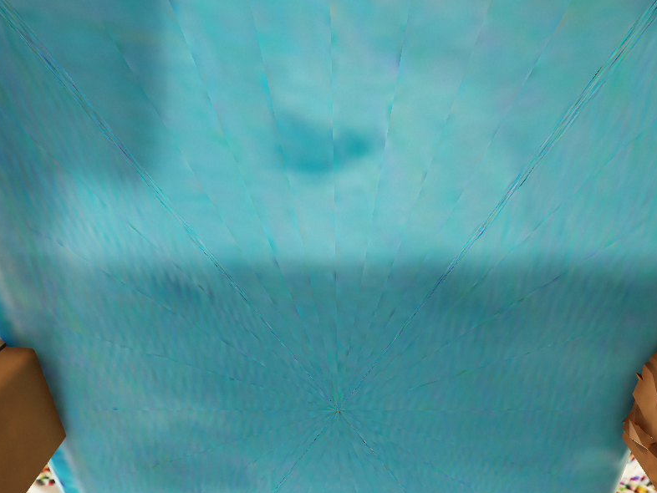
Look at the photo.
<question>If I'm looking through this camera, how far away is the spot at column 394, row 454?</question>
<answer>Roughly 0.054 m.</answer>
<question>Tell me how far it is between the spot at column 449, row 39 and the spot at column 435, row 263.</question>
<answer>Roughly 0.019 m.</answer>
<question>Need to know the nearer one: the spot at column 105, row 462 or the spot at column 449, row 39.</question>
<answer>The spot at column 449, row 39.</answer>
<question>Can you tell how far the spot at column 435, row 263 is from the camera?</question>
<answer>Roughly 0.043 m.</answer>
<question>Report the point-to-point distance between the spot at column 603, row 352 and the spot at column 394, row 454.</question>
<answer>Roughly 0.026 m.</answer>
<question>Find out if the spot at column 328, row 328 is farther than 0.02 m from the camera
Return a boolean.</question>
<answer>True</answer>
